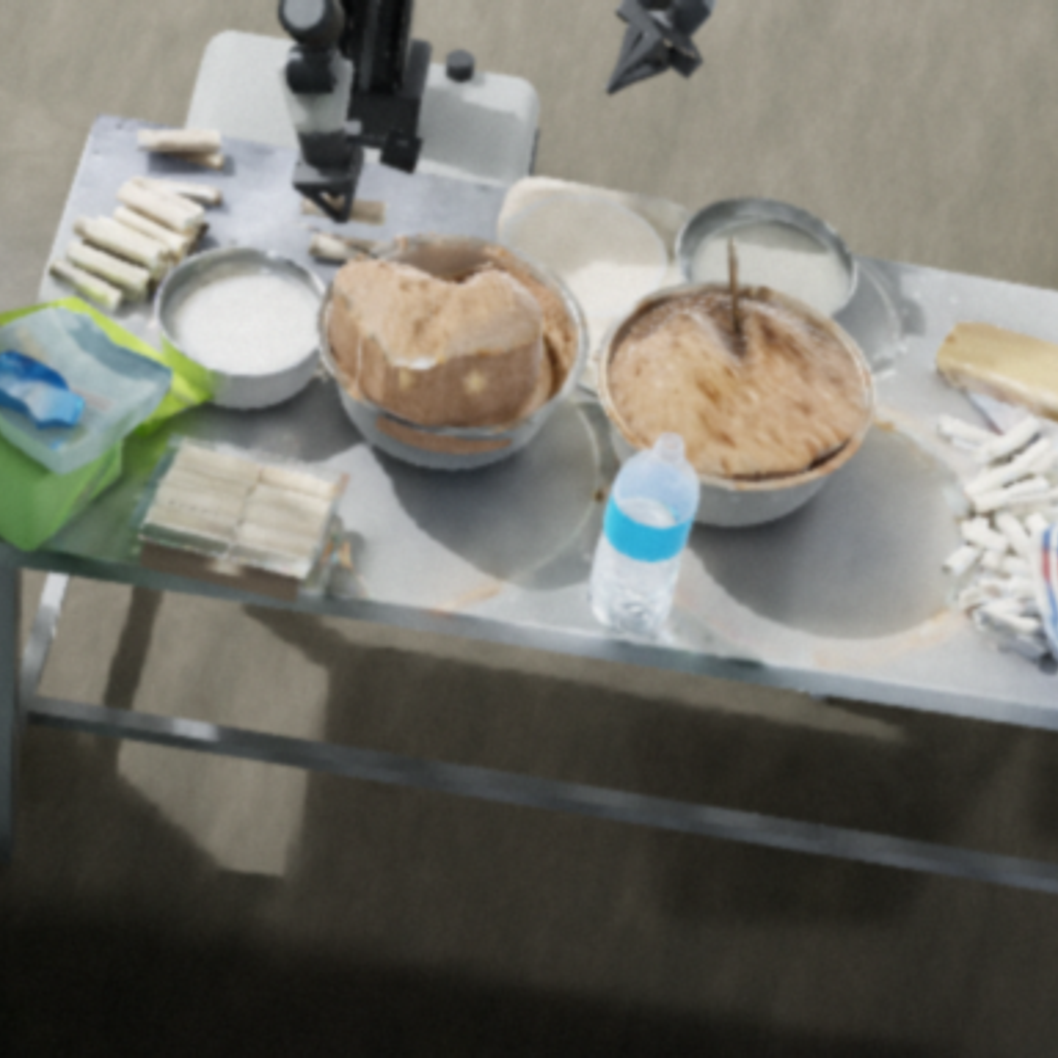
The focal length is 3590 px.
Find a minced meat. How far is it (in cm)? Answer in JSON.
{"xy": [455, 337], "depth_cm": 383.5}
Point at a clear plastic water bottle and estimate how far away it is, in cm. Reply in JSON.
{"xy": [648, 513], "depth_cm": 367.6}
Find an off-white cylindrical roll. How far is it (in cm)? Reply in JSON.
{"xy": [128, 194], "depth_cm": 412.6}
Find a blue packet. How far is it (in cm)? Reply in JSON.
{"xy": [56, 409], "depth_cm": 372.7}
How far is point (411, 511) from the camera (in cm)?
391.7
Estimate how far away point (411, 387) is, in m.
3.821
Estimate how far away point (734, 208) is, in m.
4.209
